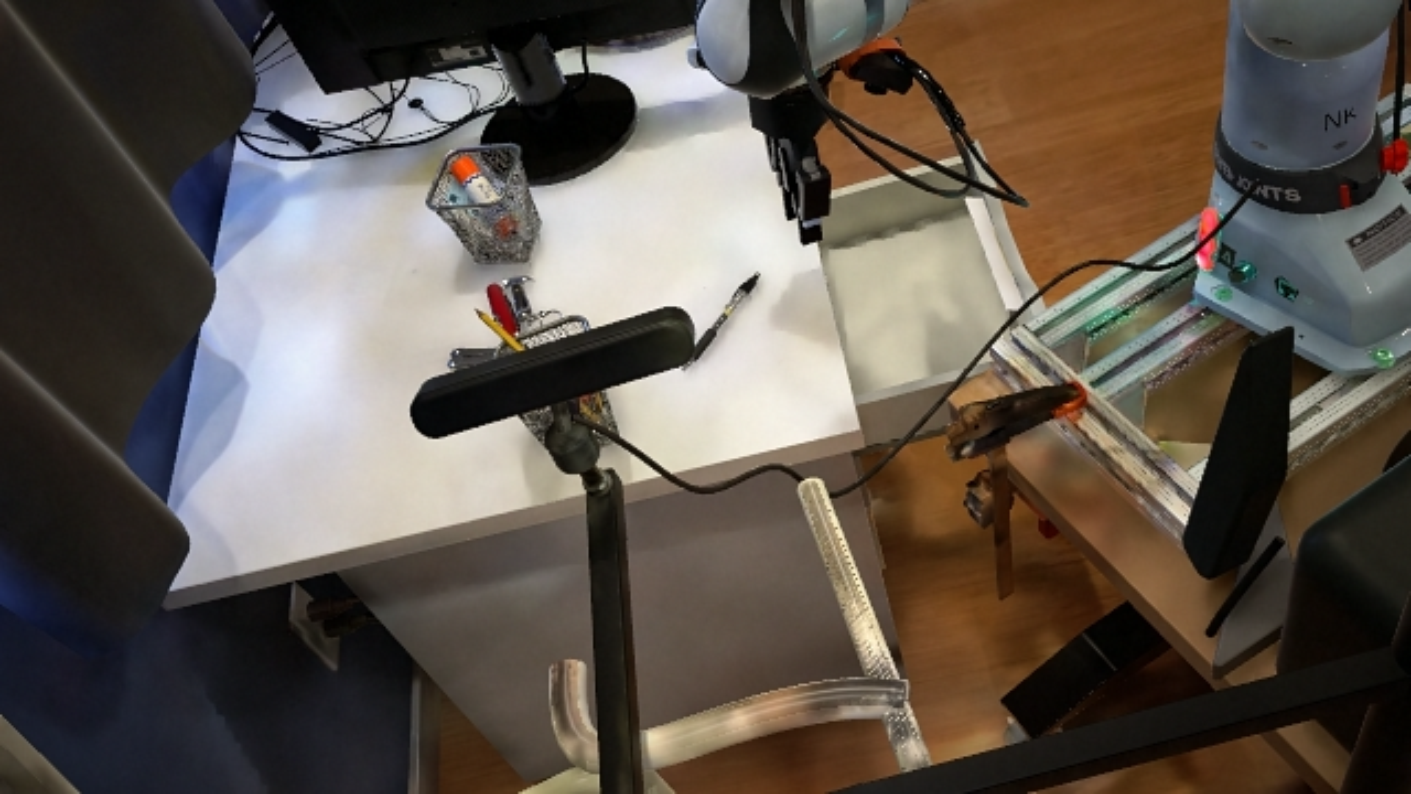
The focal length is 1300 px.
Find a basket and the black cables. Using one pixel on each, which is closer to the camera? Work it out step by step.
Basket: pixel (490, 254), depth: about 148.7 cm
Black cables: pixel (276, 122), depth: about 176.4 cm
Depths: 148.7 < 176.4
Closer to the camera: basket
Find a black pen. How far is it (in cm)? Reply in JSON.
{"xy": [713, 327], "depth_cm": 134.6}
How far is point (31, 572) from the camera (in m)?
1.027
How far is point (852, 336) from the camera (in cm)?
149.4
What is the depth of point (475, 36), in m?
1.537
